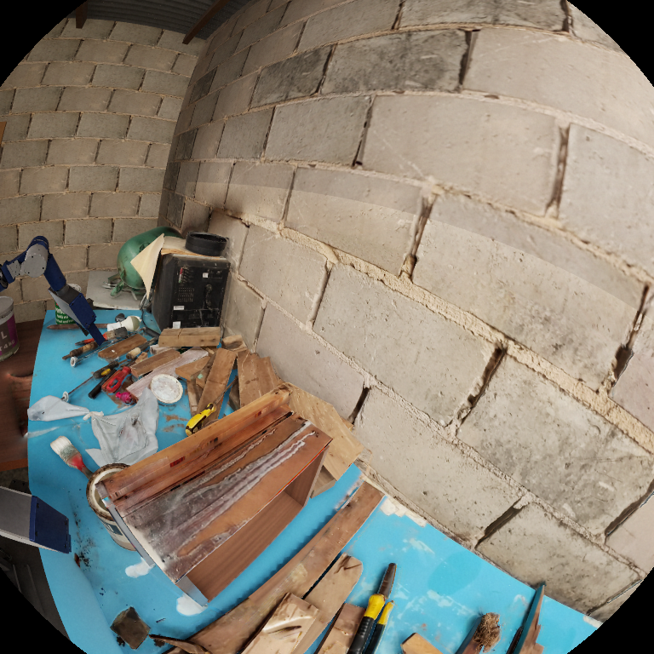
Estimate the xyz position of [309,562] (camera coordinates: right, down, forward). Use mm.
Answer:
(-29, 390, 348)

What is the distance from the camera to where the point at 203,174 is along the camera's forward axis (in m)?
1.140

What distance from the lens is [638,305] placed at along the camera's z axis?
0.222 m

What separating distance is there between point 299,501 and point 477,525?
37.2 centimetres

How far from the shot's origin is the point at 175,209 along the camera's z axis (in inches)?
57.63

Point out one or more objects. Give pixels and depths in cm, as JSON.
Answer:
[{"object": "white plastic bag", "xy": [126, 435], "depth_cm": 45.0}, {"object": "wooden block", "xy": [301, 615], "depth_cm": 24.5}, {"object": "brown wooden box", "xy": [163, 502], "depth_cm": 21.3}, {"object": "paintbrush", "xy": [67, 456], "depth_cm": 34.6}]

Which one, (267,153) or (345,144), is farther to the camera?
(267,153)

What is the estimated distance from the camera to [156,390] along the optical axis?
61.7 centimetres

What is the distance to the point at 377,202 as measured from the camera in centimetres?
52.8

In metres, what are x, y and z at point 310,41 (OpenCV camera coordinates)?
(-0.055, -0.940, 0.573)

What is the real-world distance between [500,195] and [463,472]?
500 mm

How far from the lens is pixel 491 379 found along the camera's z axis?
1.347ft

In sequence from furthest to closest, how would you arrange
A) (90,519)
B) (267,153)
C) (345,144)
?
(267,153), (345,144), (90,519)

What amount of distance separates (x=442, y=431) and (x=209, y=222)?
47.14 inches

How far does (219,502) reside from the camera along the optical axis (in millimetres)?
246

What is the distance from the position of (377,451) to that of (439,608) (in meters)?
0.379

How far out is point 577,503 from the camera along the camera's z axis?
276 mm

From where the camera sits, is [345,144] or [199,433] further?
[345,144]
